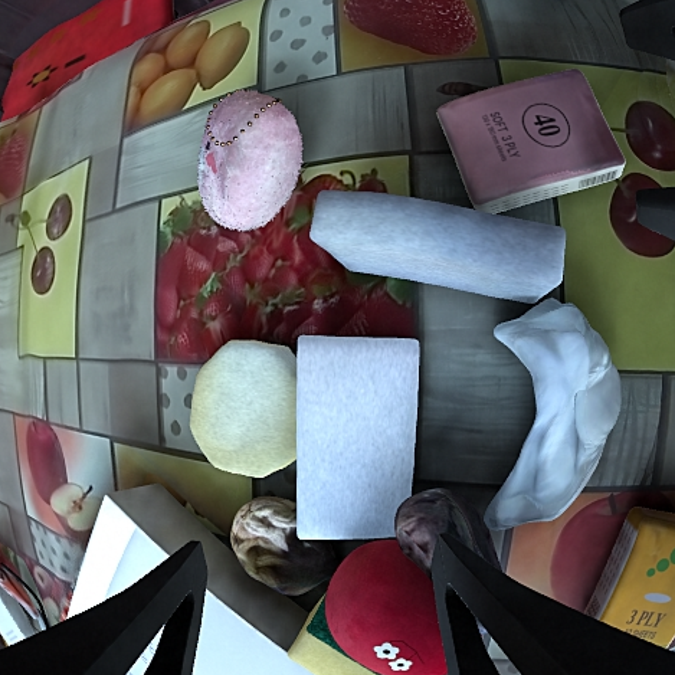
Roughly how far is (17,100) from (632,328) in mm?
809

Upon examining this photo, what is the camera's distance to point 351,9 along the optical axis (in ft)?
0.623

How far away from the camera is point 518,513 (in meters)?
0.151

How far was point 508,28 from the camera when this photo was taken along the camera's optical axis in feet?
0.541

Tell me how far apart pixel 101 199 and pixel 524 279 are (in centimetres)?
27.9

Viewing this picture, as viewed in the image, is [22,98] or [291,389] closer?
[291,389]

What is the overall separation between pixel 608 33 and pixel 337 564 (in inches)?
12.80

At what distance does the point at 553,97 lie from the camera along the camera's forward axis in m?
0.138

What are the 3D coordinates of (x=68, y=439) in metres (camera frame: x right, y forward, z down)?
(-0.210, 0.264, 0.078)

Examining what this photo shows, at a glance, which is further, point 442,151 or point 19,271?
point 19,271

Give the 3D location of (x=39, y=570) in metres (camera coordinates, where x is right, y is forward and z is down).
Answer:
(-0.305, 0.291, 0.237)

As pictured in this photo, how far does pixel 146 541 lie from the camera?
23.3cm

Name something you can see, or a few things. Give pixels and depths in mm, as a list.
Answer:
- pink plush pendant [230, 183]: 164 mm
- white rectangular block [337, 451]: 164 mm
- yellow tissue pack [662, 587]: 117 mm
- crumpled white cloth [582, 403]: 132 mm

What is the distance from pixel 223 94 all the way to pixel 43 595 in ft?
1.610

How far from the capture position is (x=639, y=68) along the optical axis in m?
0.145

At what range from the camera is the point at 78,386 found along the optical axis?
25.9 centimetres

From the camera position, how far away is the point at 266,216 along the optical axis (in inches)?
7.27

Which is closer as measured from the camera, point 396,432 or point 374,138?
point 396,432
